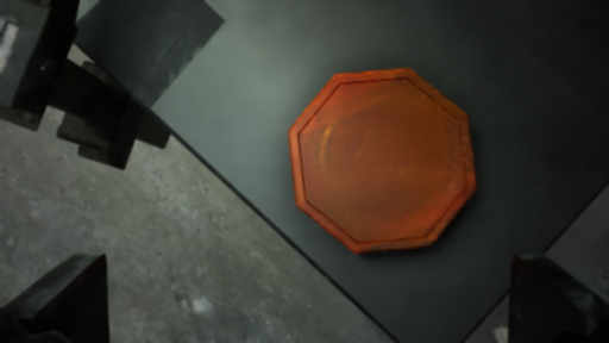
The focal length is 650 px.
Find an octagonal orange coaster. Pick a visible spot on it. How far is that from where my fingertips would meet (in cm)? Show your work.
Where the fingertips would meet: at (307, 281), depth ~ 15.3 cm
Octagonal orange coaster: at (355, 175), depth ~ 22.9 cm
Forward = object depth - fingertip depth = 22.9 - 15.3 = 7.6 cm
Right of the fingertips ~ 1.7 cm
Down from the fingertips ~ -2.4 cm
Straight-line distance = sqrt(forward**2 + right**2 + down**2) = sqrt(7.6**2 + 1.7**2 + (-2.4)**2) = 8.1 cm
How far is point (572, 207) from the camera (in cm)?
23.6
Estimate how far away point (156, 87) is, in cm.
23.6
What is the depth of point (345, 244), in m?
0.228
